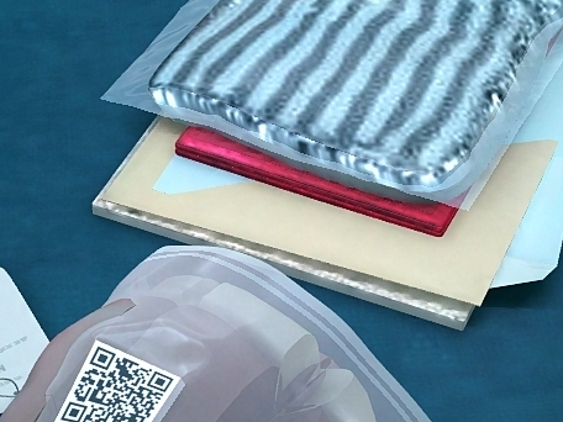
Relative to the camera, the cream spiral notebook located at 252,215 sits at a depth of 999 mm.
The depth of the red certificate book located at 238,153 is 1024 mm.
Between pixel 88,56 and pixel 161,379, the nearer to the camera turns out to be pixel 161,379.
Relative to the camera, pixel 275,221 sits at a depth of 995 mm.
